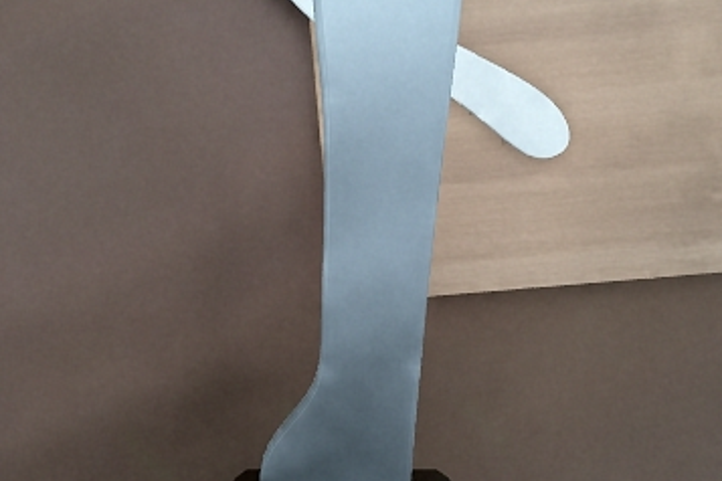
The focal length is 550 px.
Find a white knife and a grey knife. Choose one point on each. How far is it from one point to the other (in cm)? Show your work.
White knife: pixel (480, 85), depth ≈ 24.3 cm
Grey knife: pixel (379, 71), depth ≈ 9.0 cm
Gap across the image ≈ 6.1 cm
Depth gap = 24.3 − 9.0 = 15.3 cm
Straight-line distance = √(gap across the image² + depth gap²) = √(6.1² + 15.3²) = 16.5 cm
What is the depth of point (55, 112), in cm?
26.4
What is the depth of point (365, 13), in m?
0.089
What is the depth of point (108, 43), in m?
0.261
